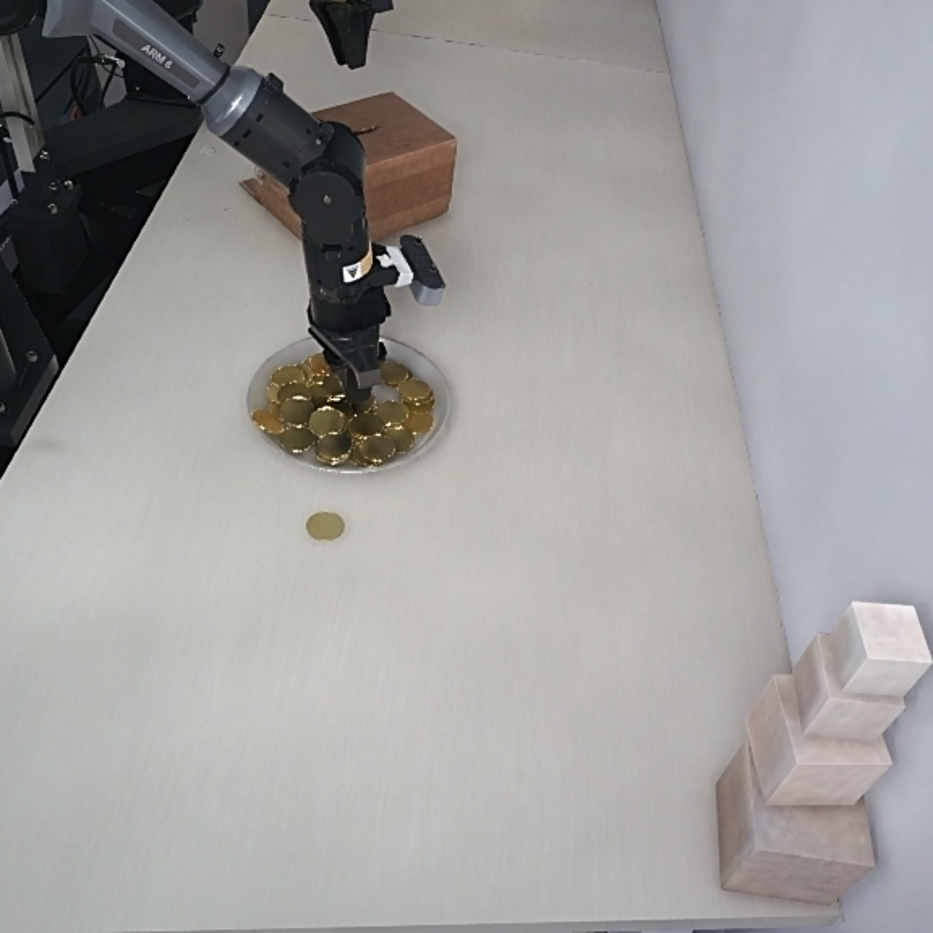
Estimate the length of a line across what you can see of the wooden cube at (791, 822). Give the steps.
Physical size ~ 11.2 cm
Edges: (716, 811), (869, 834)
Size in the image = sqrt((869 - 716)**2 + (834 - 811)**2) = 155 px
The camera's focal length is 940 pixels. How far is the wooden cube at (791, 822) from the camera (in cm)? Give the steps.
Depth = focal length * physical size / size in the image = 940 * 11.2 / 155 = 67.9 cm
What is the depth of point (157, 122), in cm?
122.7
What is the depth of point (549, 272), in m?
1.152
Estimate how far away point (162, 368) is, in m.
0.954
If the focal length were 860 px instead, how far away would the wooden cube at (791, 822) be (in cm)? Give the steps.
Depth = focal length * physical size / size in the image = 860 * 11.2 / 155 = 62.1 cm
